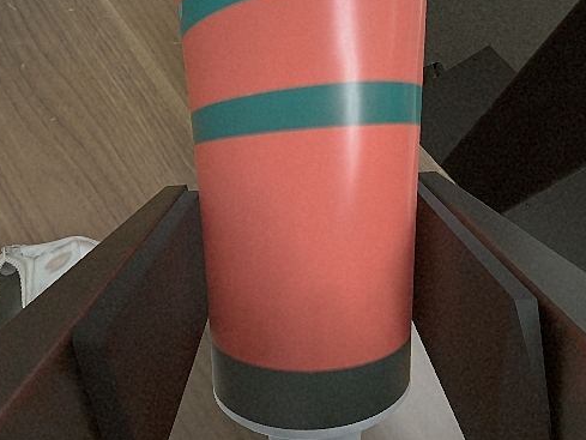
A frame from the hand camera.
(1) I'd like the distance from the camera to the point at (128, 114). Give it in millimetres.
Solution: 263 millimetres
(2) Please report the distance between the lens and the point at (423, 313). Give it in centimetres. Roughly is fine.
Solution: 6 centimetres
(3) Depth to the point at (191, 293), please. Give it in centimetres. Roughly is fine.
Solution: 6 centimetres
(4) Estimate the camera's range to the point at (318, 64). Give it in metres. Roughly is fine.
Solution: 0.05 metres
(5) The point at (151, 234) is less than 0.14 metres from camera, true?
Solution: yes
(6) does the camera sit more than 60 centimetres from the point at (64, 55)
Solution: no
